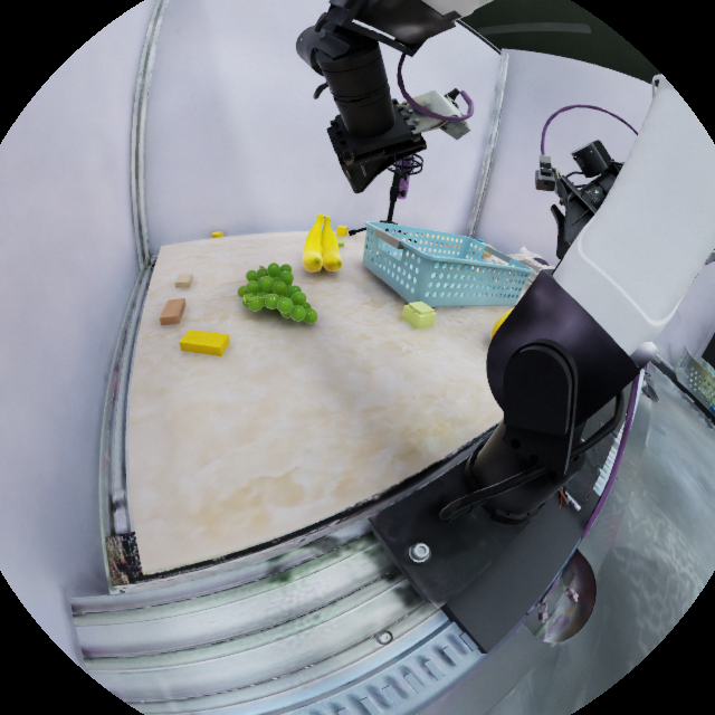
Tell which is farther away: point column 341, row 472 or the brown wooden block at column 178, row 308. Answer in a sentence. It's the brown wooden block at column 178, row 308.
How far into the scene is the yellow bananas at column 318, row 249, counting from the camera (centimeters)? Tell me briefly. Close to 51.0 centimetres.
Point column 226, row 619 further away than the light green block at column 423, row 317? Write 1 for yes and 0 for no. 0
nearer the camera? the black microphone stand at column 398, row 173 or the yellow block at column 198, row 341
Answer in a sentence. Pretty sure it's the yellow block.
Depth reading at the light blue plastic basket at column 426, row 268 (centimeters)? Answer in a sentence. It's 37.6 centimetres away.
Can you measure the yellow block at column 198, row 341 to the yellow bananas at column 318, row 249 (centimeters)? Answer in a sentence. I get 32.0 centimetres.
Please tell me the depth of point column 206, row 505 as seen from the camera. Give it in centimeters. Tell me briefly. Roughly 15.1 centimetres.
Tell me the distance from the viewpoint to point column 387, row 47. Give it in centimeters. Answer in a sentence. It's about 49.1 centimetres away.
